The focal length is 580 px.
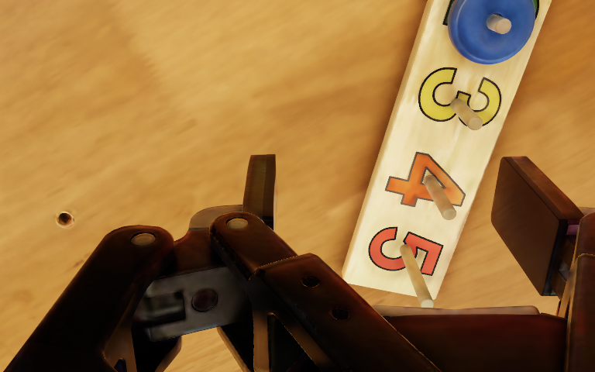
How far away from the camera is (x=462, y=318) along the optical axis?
0.097 metres

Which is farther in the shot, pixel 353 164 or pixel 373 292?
pixel 373 292

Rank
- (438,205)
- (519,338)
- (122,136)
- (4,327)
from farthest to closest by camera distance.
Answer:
(4,327)
(122,136)
(438,205)
(519,338)

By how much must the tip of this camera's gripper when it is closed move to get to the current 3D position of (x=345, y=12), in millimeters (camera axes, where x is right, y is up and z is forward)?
(-3, 81, 106)

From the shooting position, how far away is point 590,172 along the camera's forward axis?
0.315 metres

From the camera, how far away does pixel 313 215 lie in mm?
317

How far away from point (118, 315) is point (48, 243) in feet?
0.806

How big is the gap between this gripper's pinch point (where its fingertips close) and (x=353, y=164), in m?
0.136

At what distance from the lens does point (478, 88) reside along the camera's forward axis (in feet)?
0.927

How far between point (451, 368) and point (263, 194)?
65 millimetres

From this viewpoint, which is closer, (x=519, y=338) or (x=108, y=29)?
(x=519, y=338)

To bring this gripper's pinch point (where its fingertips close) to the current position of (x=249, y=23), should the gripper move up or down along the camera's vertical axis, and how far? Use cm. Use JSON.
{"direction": "up", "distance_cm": 7.5}

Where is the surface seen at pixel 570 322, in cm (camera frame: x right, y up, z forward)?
(4.1, -2.1, 8.8)

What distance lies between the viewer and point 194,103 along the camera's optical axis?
0.953 feet

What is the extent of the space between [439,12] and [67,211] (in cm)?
21.3

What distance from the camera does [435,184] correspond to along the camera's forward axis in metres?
0.287

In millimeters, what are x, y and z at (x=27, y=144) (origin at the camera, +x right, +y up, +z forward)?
(-136, 21, 294)

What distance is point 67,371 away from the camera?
82 millimetres

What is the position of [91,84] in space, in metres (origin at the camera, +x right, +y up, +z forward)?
(-0.101, 0.050, 0.284)

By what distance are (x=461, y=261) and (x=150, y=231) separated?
251 mm

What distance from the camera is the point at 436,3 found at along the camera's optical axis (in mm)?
267

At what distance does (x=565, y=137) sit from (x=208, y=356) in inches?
9.29

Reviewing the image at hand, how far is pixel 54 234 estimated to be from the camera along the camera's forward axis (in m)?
0.314

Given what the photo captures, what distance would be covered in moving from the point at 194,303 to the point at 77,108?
0.661 feet

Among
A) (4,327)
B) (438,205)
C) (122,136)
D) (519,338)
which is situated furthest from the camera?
(4,327)

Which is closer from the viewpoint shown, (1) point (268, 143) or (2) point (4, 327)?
(1) point (268, 143)

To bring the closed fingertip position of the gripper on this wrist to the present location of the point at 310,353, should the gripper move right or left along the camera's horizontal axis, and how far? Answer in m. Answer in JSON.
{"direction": "left", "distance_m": 0.023}
